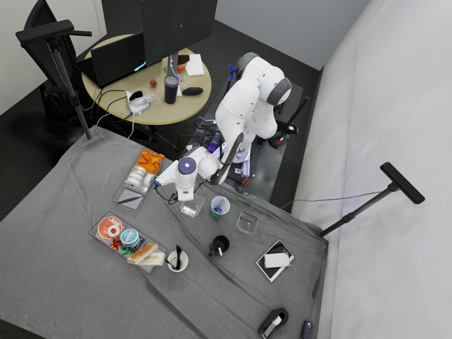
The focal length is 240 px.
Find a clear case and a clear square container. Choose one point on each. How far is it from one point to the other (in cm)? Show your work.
Clear case: pixel (241, 226), depth ~ 132.2 cm
Clear square container: pixel (190, 210), depth ~ 129.0 cm
Gap across the image ~ 28.7 cm
Depth gap = 132.2 - 129.0 = 3.2 cm
Distance = sqrt(gap across the image**2 + depth gap**2) = sqrt(28.7**2 + 3.2**2) = 28.9 cm
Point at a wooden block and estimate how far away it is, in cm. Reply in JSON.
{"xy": [142, 253], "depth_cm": 105.4}
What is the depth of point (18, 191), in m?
1.79
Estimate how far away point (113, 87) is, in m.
1.58
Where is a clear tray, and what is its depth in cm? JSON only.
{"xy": [132, 206], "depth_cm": 122.6}
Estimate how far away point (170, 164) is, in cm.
139.7
